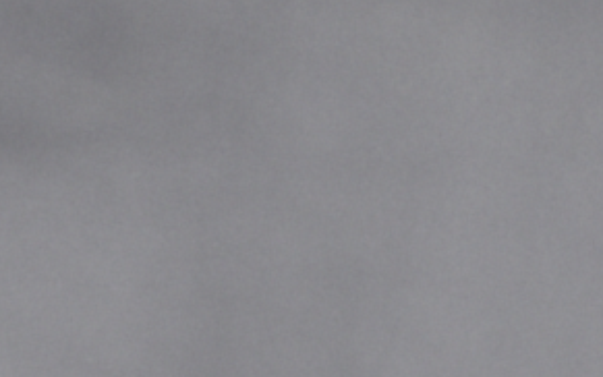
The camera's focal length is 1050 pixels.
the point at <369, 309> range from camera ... 37.0 cm.
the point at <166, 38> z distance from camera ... 36.3 cm.
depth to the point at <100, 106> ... 36.8 cm.
